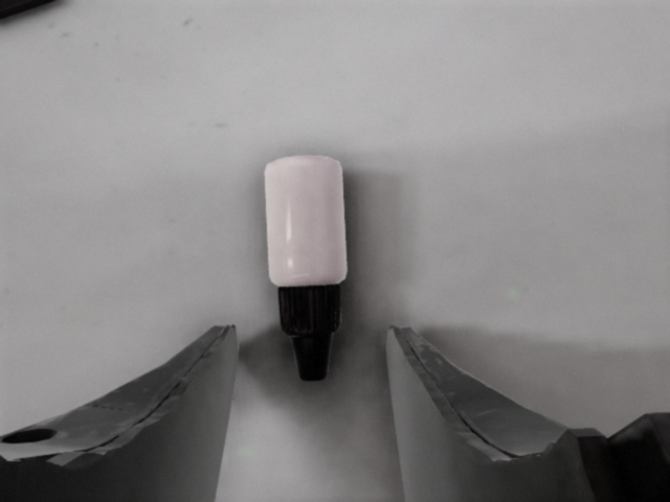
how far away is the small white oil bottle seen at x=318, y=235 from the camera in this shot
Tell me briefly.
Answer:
Maybe 5.3 inches.
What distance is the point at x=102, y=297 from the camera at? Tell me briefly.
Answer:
Depth: 6.0 inches.
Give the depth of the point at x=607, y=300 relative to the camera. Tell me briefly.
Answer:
Approximately 6.0 inches.
